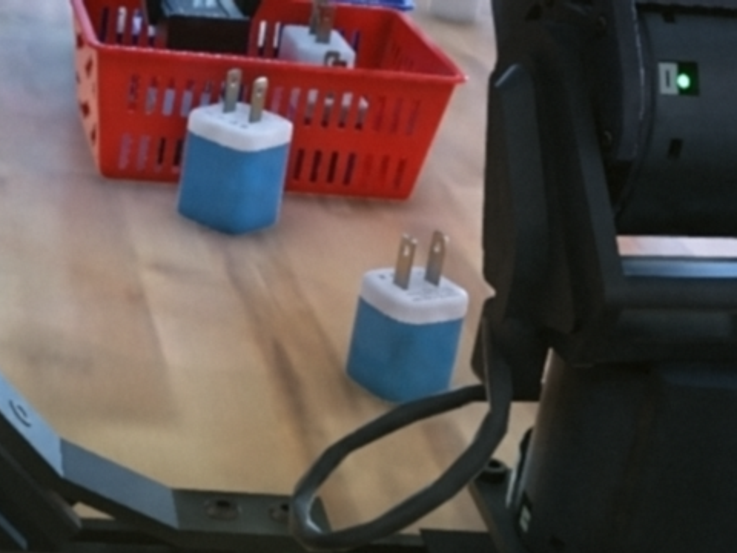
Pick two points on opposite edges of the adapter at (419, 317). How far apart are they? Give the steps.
True span ≈ 3.4 cm
Opposite edges: (356, 305), (463, 326)
Apparent span = √((463 − 356)² + (326 − 305)²) = 109 px
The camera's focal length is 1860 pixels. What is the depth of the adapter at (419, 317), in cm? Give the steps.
Distance = focal length × true span / apparent span = 1860 × 3.4 / 109 = 58.0 cm
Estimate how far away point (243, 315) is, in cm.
63.1
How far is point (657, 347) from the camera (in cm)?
38.8
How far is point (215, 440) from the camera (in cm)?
54.3
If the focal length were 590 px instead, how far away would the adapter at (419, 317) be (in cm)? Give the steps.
Distance = focal length × true span / apparent span = 590 × 3.4 / 109 = 18.4 cm
